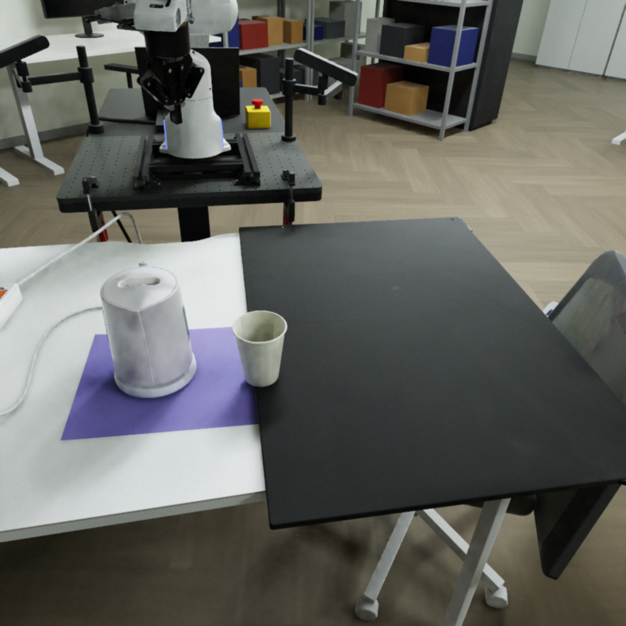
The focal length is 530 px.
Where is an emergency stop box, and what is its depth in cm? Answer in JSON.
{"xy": [260, 120], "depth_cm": 183.9}
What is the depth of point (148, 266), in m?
0.899
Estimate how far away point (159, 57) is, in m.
0.908
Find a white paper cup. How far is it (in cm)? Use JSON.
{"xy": [256, 338], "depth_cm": 92.4}
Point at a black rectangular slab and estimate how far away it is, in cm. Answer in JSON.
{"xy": [416, 316], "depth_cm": 108.4}
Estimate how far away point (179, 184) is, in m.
1.385
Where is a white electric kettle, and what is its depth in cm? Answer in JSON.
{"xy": [141, 307], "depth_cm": 79.2}
